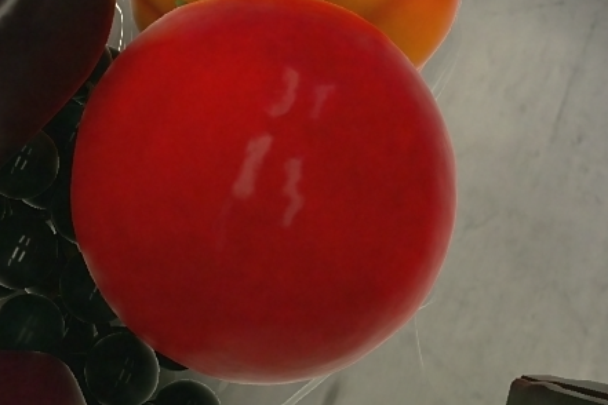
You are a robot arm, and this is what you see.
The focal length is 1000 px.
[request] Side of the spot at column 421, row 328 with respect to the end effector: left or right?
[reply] Right.
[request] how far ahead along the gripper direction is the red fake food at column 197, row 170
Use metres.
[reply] 0.038 m.
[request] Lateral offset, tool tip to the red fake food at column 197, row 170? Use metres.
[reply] Left: 0.001 m.
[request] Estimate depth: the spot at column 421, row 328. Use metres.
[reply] 0.265 m.
